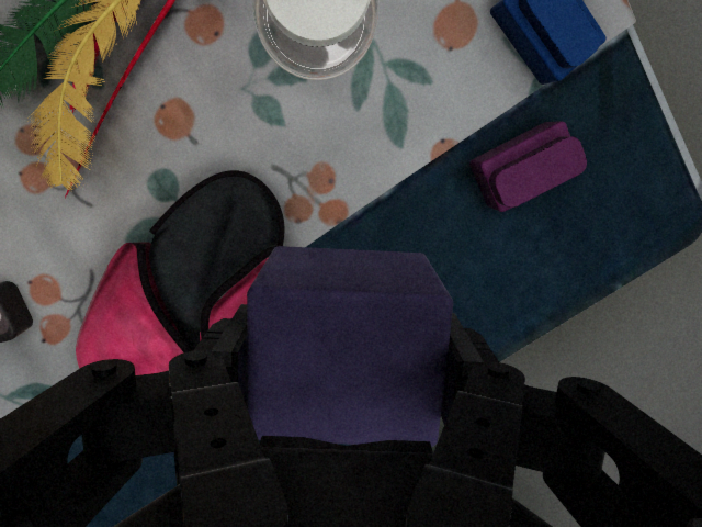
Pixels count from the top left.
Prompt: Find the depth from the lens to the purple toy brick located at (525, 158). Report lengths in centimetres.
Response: About 30.0cm.

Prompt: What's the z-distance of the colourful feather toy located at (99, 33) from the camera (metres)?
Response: About 0.252m.

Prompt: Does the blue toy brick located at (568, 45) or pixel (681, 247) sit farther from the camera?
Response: Pixel (681, 247).

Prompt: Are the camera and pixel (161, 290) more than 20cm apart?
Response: Yes.

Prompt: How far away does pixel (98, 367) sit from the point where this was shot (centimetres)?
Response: About 10.4cm.

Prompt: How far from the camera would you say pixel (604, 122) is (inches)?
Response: About 13.1in.

